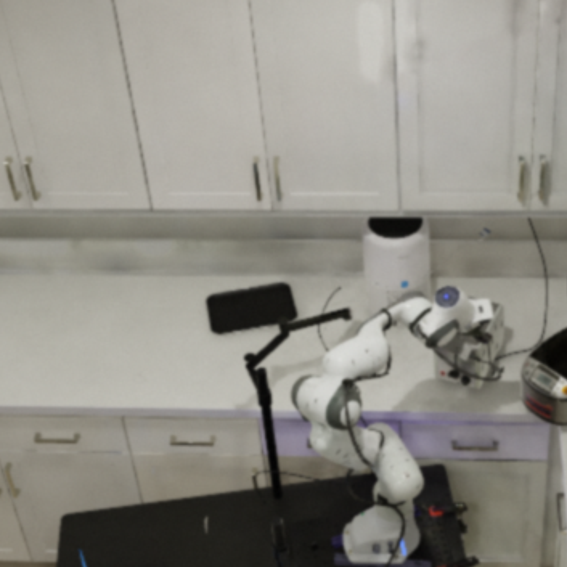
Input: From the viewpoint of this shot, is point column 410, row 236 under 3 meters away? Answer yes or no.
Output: No
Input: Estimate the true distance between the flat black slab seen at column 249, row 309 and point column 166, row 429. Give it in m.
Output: 0.52
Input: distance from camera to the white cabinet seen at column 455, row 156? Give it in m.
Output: 3.53
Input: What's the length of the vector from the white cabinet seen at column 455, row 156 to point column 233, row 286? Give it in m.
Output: 1.09
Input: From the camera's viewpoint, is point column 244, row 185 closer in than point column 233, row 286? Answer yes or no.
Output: Yes
